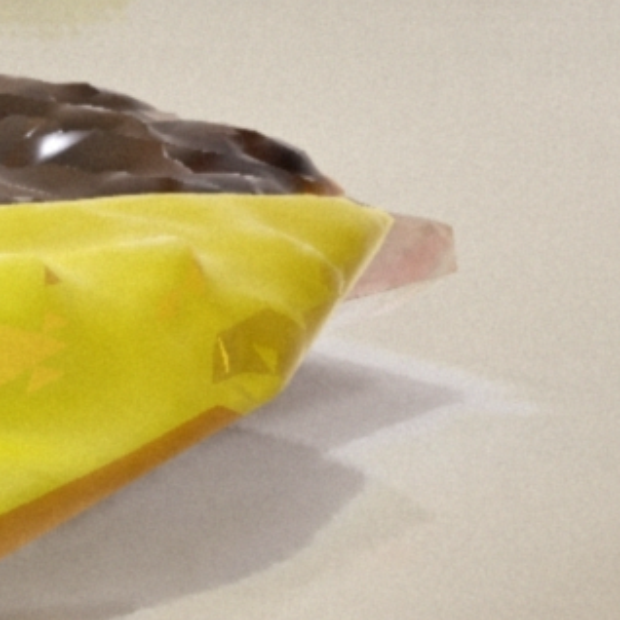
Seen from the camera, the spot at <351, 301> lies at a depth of 430 mm.
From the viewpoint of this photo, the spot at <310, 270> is 293 mm away.
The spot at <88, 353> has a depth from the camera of 261 mm.
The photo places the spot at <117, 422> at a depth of 256 mm.
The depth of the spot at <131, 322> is 268 mm.
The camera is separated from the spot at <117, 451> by 251 mm.
